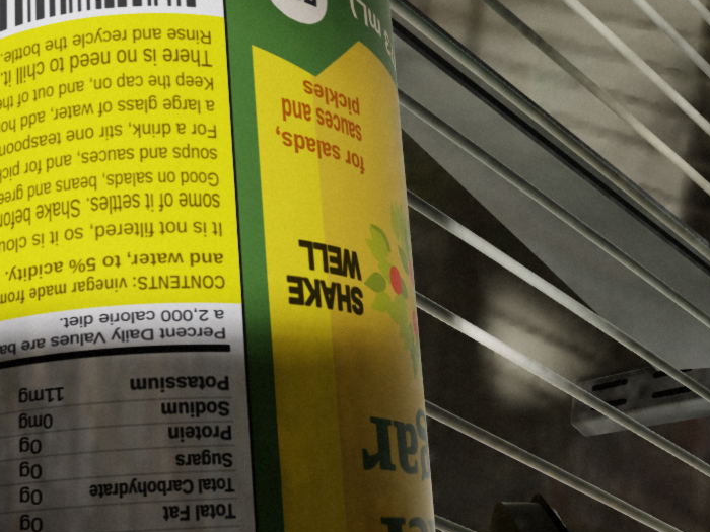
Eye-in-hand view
If the hand keeps moving straight where it points, how far until the fingertips are level with the surface at (590, 312)?
About 138mm.
Does aligning the hand with the surface at (590, 312) involve moving right? Answer yes or no.
Yes.
distance gripper fingertips→the surface at (577, 361)?
My estimate: 405mm.
